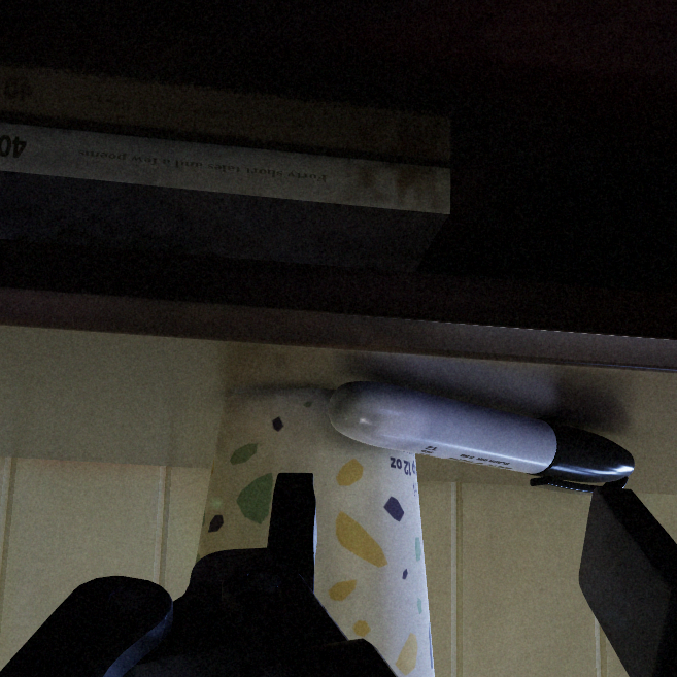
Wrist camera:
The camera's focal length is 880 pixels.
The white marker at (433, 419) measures 18 mm across.
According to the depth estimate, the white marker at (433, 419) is 243 mm from the camera.
